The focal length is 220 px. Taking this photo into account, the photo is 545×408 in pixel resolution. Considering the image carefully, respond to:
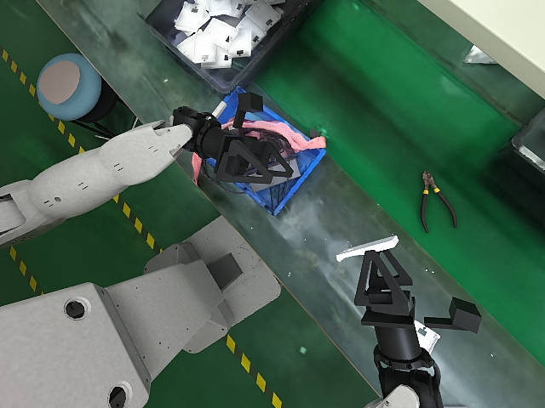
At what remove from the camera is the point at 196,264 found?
717mm

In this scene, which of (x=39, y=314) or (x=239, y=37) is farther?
(x=239, y=37)

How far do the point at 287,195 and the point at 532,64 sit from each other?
1.384 feet

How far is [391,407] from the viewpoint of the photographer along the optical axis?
0.974 ft

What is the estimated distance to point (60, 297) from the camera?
0.884 ft

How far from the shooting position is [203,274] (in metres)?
0.72

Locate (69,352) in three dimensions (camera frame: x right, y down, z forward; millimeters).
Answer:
(-228, 167, 246)

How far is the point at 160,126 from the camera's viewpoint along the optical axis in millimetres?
455

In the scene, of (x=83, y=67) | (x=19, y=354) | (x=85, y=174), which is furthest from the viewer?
(x=83, y=67)

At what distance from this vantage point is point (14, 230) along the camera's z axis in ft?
1.38

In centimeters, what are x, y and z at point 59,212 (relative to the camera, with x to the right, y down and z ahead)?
(-41.3, 1.6, 42.3)

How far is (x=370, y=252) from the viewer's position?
0.32 m

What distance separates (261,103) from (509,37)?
11.37 inches

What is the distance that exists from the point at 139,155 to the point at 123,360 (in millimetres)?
320

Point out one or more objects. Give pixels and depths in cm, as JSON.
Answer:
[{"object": "black handled pliers", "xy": [429, 181], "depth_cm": 56.1}, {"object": "white plastic casing", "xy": [363, 248], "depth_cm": 32.9}, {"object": "pink mesh fabric", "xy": [289, 133], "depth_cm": 52.8}, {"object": "round blue seat", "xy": [78, 93], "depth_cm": 103.2}]

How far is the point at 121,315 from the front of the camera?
1.280 ft

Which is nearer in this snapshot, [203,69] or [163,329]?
[163,329]

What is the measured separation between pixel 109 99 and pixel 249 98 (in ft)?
3.72
